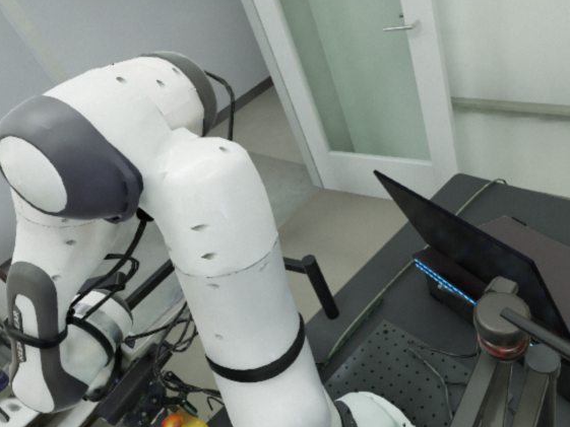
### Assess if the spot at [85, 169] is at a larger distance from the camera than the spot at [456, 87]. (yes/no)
No

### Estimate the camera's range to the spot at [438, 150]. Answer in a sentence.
The spot at [438, 150] sits about 217.8 centimeters away.

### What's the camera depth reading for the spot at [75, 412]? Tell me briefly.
Close to 168.3 centimeters.

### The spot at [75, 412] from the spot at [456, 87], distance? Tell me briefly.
Roughly 212.6 centimeters.

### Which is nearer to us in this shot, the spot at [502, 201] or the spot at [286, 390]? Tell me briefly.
The spot at [286, 390].

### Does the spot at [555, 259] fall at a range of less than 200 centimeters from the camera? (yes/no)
Yes

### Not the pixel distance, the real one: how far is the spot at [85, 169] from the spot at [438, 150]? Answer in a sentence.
I'd say 203.9 centimeters.

